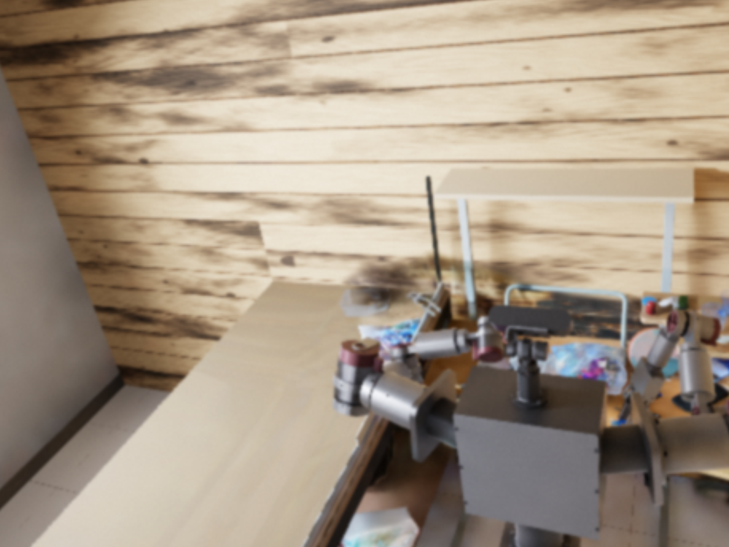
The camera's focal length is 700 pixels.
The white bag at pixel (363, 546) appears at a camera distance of 2.40 m.
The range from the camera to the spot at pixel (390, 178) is 2.54 m.
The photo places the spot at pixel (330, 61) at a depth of 2.39 m.
